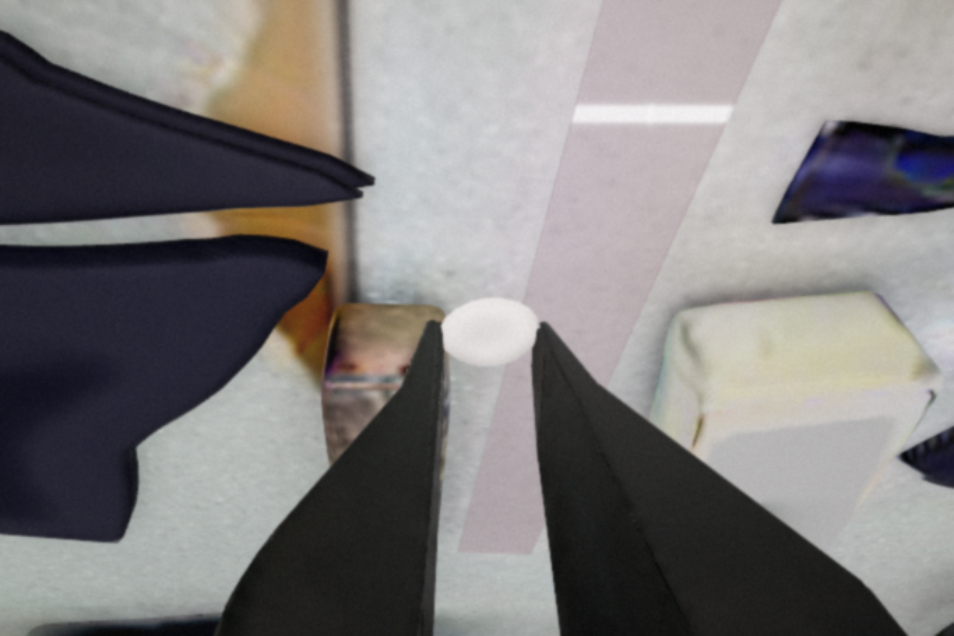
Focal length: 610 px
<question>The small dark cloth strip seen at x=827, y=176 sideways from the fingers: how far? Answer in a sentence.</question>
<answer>The left/right displacement of the small dark cloth strip seen at x=827, y=176 relative to the tool tip is 4.9 in right.</answer>
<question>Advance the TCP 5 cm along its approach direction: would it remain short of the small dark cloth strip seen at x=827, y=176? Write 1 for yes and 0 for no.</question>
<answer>1</answer>
